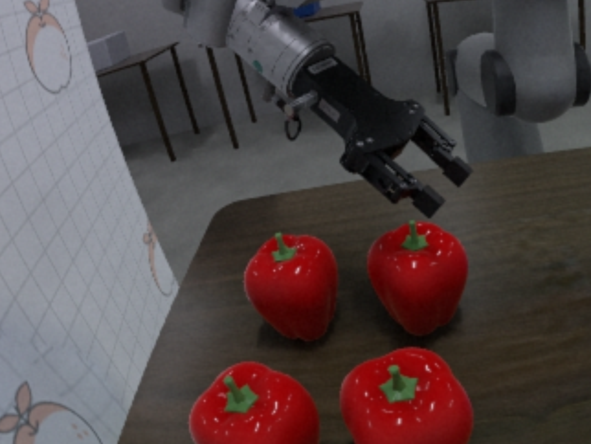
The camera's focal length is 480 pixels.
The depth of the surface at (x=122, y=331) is 90.8 cm.
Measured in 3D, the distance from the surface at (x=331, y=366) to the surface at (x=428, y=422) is 17.5 cm.
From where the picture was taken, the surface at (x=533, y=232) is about 48.9 cm away.
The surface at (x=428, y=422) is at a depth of 24.0 cm.
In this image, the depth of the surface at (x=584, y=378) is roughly 31.3 cm.
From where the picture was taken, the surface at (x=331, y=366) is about 41.0 cm away.
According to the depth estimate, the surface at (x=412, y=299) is 36.0 cm from the camera.
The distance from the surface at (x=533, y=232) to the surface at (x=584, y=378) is 21.4 cm.
